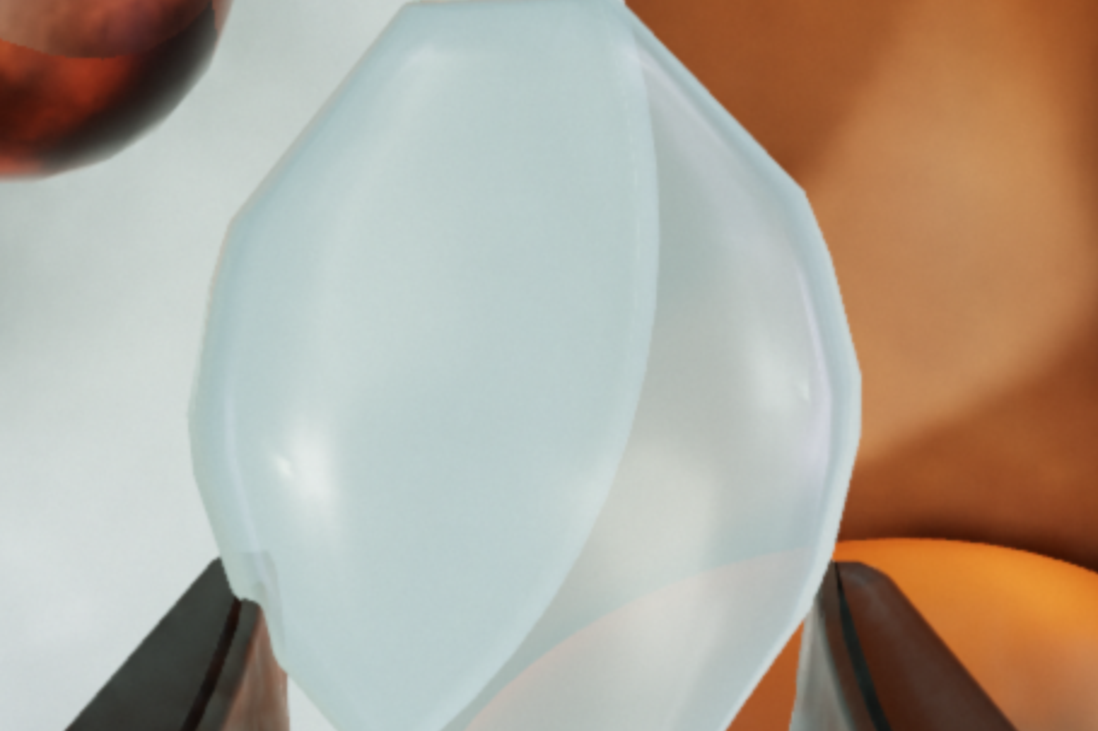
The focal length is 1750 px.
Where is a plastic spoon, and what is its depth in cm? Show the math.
Pixel: (481, 372)
Edges: (188, 401), (861, 401)
Span in pixels = 861 - 188 = 673 px
Actual span ≈ 3.5 cm
Distance = focal length × actual span / span in pixels = 1750 × 3.5 / 673 = 9.1 cm
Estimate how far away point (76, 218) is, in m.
0.22
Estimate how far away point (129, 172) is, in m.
0.21
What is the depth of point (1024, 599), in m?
0.24
